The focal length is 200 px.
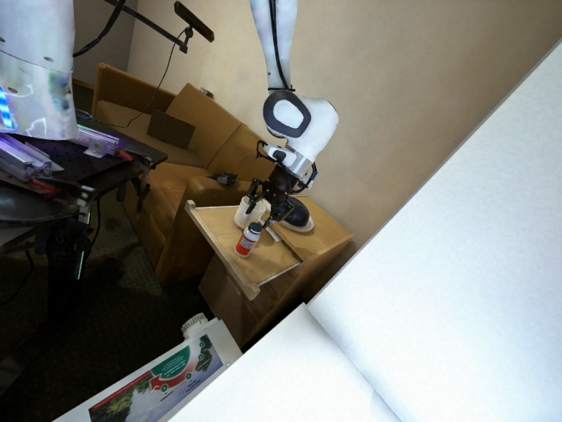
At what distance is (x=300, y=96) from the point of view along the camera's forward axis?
44.5 centimetres

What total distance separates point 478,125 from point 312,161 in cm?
29.5

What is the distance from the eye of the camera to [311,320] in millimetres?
429

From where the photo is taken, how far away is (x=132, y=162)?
62.6 centimetres

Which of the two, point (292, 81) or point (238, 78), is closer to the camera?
point (292, 81)

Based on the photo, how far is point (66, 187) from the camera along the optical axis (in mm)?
394

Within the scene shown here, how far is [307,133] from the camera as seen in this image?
457mm

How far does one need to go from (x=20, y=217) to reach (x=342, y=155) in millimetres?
1214

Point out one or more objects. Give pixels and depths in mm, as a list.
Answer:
- dark rectangular panel (178, 129): 1491 mm

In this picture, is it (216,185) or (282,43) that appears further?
(216,185)

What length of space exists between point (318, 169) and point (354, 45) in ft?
2.287

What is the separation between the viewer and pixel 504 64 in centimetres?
77.8

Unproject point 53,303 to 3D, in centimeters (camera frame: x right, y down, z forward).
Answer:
(-78.4, 31.9, 67.6)

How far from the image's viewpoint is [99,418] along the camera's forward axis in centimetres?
29.3

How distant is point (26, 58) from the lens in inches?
14.10

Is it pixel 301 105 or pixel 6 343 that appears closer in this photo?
pixel 301 105

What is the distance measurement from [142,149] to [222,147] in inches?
32.81

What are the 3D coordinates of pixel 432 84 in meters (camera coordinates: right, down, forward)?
(0.705, -0.586, 0.909)
